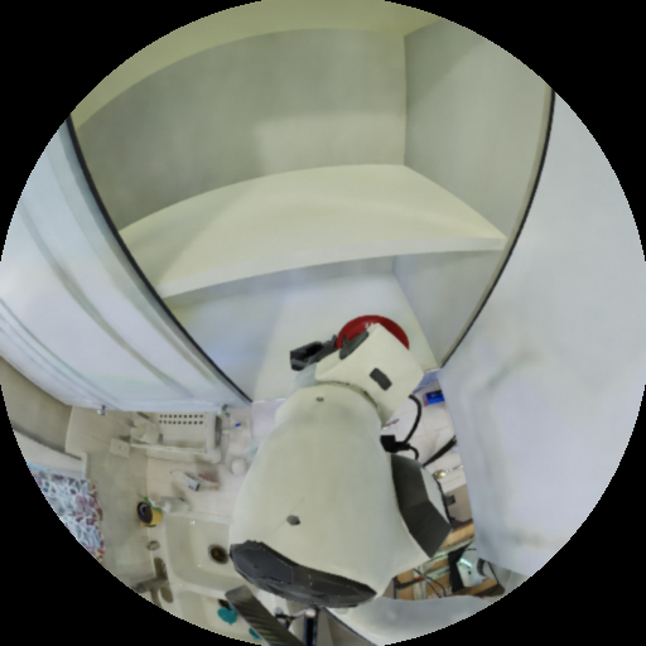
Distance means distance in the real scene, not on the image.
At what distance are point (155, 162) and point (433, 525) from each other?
0.602 m

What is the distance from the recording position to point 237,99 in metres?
0.221

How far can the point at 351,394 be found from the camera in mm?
154

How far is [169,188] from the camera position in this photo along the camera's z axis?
31.6 centimetres

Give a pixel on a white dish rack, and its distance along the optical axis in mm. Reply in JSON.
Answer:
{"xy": [177, 442], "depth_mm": 753}

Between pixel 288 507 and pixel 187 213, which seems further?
pixel 187 213

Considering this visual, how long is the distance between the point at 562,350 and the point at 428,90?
38.4 cm

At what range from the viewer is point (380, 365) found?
0.559 ft

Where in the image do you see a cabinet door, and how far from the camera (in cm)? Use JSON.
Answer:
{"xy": [77, 393], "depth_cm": 29.7}

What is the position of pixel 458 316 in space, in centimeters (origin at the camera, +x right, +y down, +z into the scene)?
(21.0, -1.1, 30.8)

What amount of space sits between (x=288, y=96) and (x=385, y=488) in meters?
0.488

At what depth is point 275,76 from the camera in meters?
0.200

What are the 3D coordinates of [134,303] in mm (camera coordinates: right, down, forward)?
(-173, -18, 157)

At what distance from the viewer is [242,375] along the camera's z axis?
42.2 centimetres

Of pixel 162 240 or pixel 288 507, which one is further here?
pixel 162 240

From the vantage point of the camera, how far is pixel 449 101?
0.527 ft

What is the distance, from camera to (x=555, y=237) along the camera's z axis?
0.111 meters

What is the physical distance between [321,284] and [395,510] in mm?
515

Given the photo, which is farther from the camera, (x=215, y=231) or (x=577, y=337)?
(x=215, y=231)
